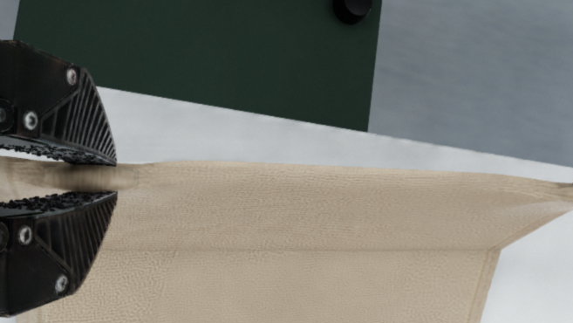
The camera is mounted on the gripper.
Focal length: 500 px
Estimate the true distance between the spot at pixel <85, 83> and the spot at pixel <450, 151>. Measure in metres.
It comes to 0.340 m.
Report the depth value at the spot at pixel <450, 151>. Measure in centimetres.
The depth is 43.1 cm.
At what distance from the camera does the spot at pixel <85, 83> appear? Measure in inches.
The spot at pixel <85, 83> sits about 6.3 in away.
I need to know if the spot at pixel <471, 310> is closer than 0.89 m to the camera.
Yes.
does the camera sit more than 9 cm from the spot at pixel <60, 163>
Yes.
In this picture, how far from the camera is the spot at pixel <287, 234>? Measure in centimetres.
I'd say 30.3 cm.
